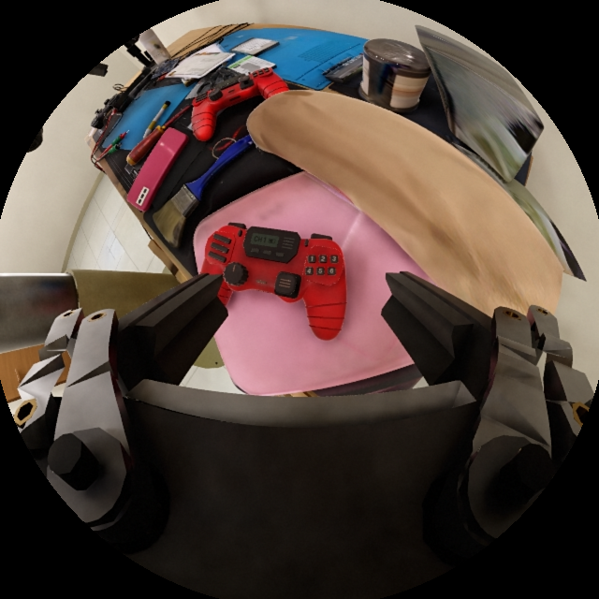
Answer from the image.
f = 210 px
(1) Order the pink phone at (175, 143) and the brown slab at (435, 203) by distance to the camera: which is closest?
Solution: brown slab
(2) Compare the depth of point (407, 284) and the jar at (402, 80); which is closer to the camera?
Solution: point (407, 284)
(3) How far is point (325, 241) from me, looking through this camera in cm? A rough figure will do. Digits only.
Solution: 19
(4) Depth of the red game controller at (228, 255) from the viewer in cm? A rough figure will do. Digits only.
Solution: 20
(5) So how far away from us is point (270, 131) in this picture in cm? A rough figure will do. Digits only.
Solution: 19
